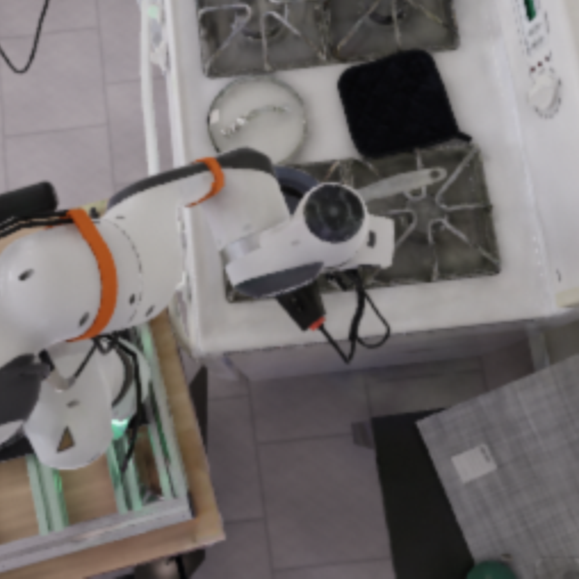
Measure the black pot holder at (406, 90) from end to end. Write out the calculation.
True size ~ 17.3 cm
Endpoints: (346, 120), (446, 94)
Apparent size = sqrt((446 - 346)**2 + (120 - 94)**2) = 103 px
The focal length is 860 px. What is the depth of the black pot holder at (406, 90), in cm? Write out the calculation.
Depth = focal length * true size / apparent size = 860 * 17.3 / 103 = 144.4 cm
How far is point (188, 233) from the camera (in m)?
1.44
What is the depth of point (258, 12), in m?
1.48
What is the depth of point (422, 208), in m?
1.38
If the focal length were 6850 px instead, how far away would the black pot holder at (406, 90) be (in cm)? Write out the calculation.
Depth = focal length * true size / apparent size = 6850 * 17.3 / 103 = 1150.5 cm
